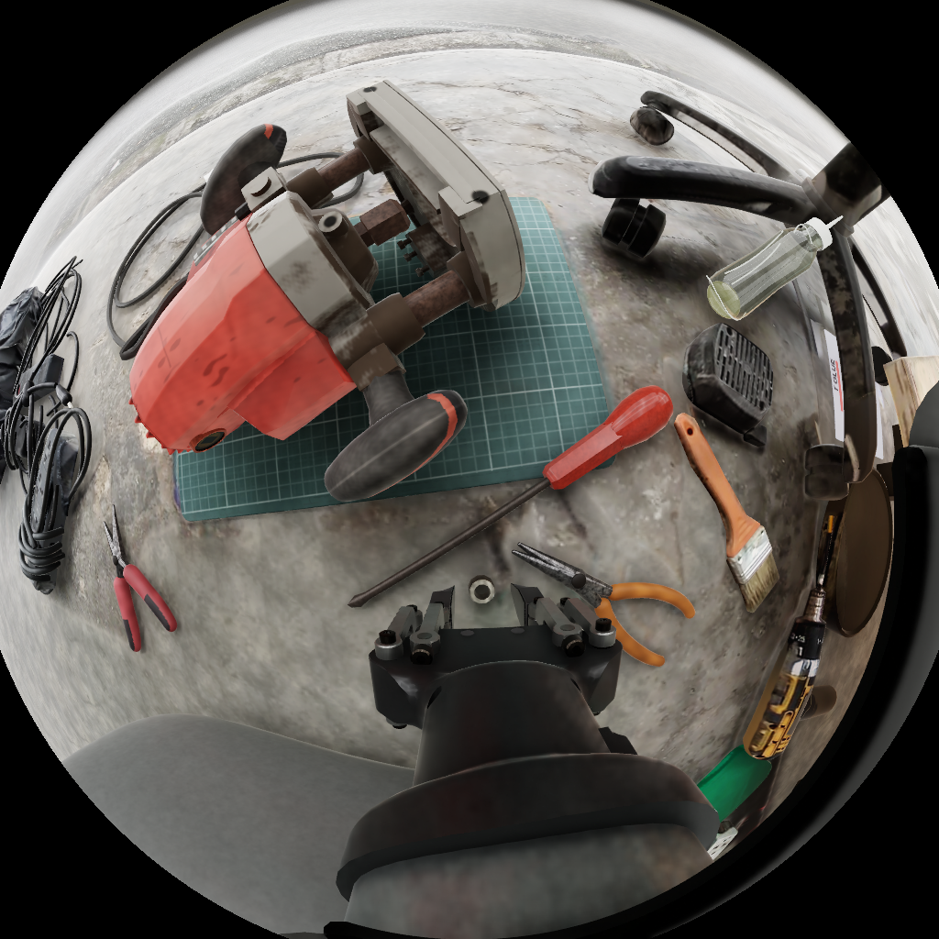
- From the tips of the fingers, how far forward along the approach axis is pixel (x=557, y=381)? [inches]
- 0.7 in
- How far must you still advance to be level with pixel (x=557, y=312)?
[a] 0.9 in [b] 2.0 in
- a
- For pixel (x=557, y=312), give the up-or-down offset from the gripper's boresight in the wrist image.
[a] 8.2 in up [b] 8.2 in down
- a
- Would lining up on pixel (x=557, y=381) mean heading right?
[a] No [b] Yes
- b
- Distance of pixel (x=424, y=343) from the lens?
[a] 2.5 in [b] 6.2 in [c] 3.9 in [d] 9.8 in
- d
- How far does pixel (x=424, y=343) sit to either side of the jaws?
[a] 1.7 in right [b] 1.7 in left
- b
